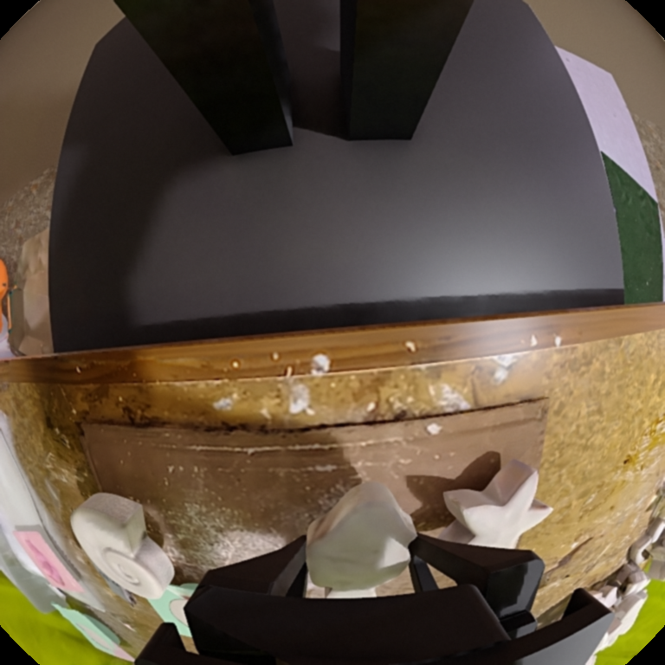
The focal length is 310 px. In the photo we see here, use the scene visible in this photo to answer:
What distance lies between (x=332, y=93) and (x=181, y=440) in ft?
0.912

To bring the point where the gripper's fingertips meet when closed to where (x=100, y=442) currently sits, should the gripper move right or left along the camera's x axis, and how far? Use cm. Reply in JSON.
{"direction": "left", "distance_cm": 15.9}

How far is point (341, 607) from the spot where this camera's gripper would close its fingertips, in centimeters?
8.4

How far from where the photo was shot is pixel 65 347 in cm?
22.8

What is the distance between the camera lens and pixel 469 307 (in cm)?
21.7

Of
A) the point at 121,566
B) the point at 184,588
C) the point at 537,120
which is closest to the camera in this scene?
the point at 121,566

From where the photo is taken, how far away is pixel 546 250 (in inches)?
8.30

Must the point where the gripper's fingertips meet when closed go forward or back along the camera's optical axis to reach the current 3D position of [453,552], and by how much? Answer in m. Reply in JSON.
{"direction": "back", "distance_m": 0.046}

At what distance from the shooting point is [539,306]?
0.216 metres

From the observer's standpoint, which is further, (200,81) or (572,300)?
(572,300)

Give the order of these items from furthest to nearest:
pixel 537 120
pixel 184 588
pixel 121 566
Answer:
1. pixel 537 120
2. pixel 184 588
3. pixel 121 566

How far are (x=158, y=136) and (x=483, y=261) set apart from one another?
304mm

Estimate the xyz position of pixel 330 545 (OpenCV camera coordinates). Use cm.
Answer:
(-0.1, 8.8, 10.6)

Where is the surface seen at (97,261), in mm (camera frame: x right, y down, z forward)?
(-218, -65, 219)

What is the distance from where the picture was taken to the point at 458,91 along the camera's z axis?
7.82 inches

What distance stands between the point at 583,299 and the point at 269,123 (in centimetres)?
29.8

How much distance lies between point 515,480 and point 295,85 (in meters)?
0.322

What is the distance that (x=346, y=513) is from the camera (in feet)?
0.347

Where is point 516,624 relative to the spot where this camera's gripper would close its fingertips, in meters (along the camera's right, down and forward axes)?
(0.039, -0.020, -0.076)

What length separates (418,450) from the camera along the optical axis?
14.2 centimetres

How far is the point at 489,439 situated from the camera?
14.1 centimetres

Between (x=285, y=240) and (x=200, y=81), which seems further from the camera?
(x=285, y=240)

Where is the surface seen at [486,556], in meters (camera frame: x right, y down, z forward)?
(0.045, 0.066, 0.065)

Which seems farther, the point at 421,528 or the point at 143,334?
the point at 143,334

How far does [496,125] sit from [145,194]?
316 mm

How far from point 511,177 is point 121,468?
363 millimetres

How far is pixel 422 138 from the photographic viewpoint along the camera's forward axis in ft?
0.673
